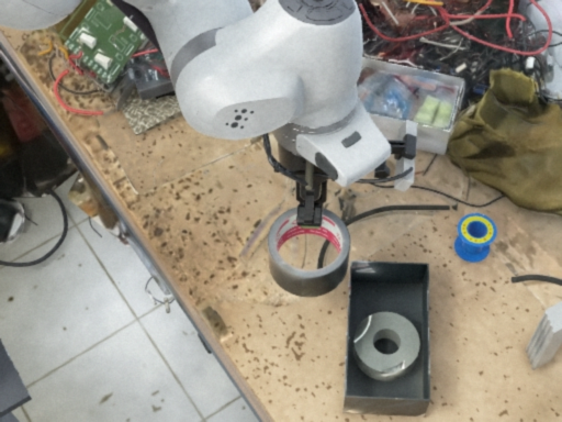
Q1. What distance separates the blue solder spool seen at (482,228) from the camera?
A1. approximately 110.9 centimeters

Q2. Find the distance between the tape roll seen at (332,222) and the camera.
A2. approximately 101.5 centimeters

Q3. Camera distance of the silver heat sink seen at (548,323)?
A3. approximately 96.2 centimeters

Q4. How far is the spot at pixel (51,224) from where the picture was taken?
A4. approximately 211.4 centimeters

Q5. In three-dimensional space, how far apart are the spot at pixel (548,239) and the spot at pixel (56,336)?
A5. approximately 121.7 centimeters

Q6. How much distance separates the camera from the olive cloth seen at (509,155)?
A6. approximately 116.8 centimeters

